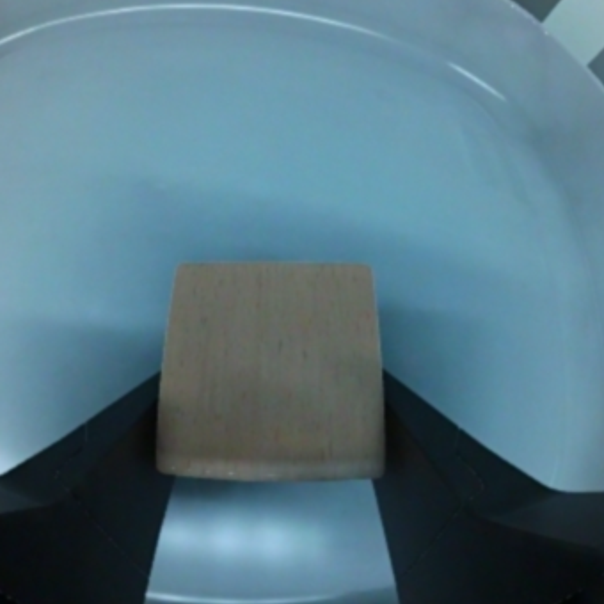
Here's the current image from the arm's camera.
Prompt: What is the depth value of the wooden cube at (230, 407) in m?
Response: approximately 0.057 meters

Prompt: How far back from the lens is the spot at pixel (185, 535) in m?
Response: approximately 0.092 meters

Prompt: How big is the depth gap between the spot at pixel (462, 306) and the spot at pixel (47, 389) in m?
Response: approximately 0.053 meters

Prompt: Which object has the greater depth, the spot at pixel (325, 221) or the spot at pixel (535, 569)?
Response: the spot at pixel (325, 221)

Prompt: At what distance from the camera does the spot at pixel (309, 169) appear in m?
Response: approximately 0.151 meters

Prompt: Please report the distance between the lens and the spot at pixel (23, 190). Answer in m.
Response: approximately 0.114 meters

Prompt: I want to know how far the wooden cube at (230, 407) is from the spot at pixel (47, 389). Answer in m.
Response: approximately 0.096 meters

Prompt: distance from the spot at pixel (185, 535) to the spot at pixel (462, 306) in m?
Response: approximately 0.161 meters

